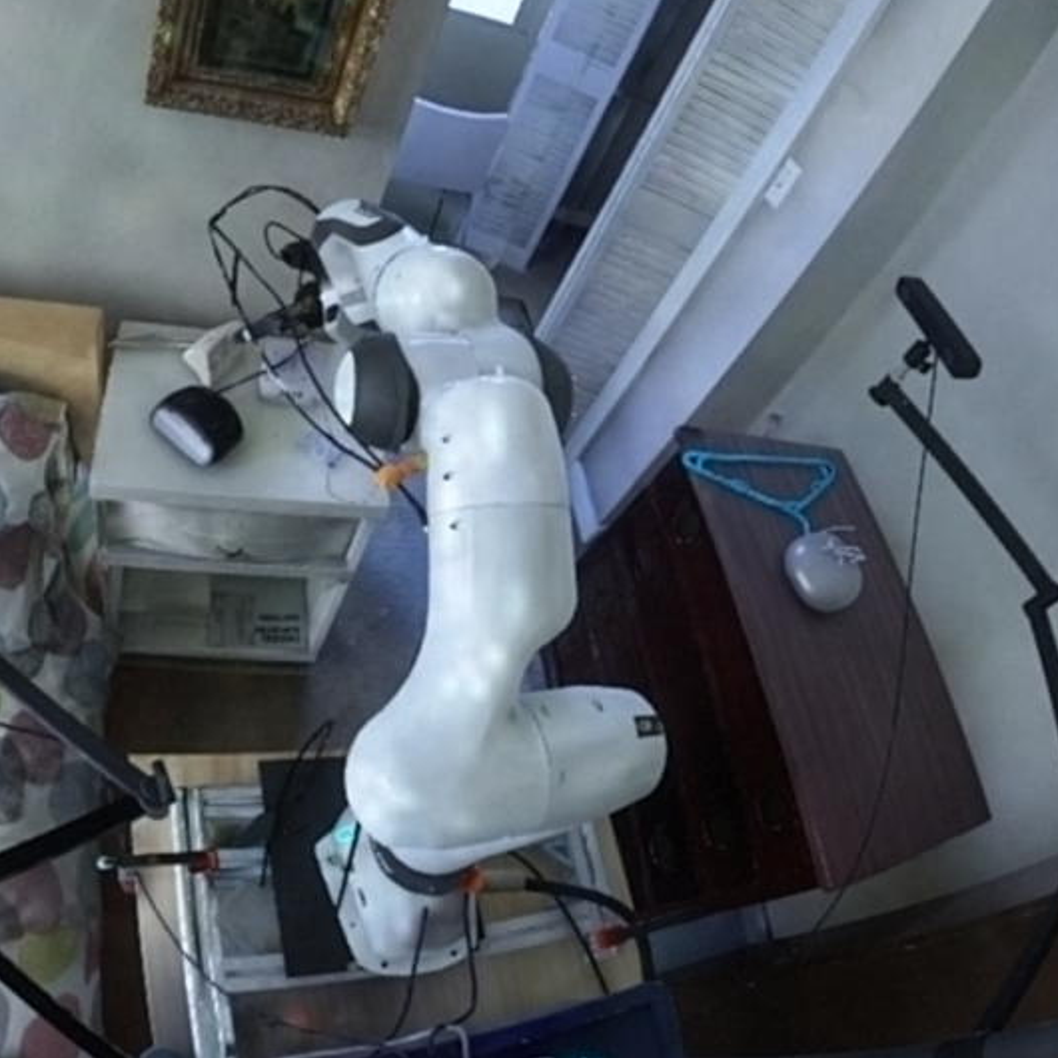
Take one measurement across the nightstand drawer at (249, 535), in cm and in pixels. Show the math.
Actual size ≈ 40.9 cm
Edge pixels: (107, 525), (351, 543)
Size in the image = √((351 - 107)² + (543 - 525)²) = 245 px
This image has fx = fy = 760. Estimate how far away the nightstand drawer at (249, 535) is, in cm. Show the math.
Distance = focal length · actual size / size in the image = 760 · 40.9 / 245 = 126.9 cm
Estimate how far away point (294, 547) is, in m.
1.237
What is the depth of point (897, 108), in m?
1.165
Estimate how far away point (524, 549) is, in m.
0.520
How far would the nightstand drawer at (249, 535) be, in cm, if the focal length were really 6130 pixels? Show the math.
Distance = focal length · actual size / size in the image = 6130 · 40.9 / 245 = 1023.3 cm
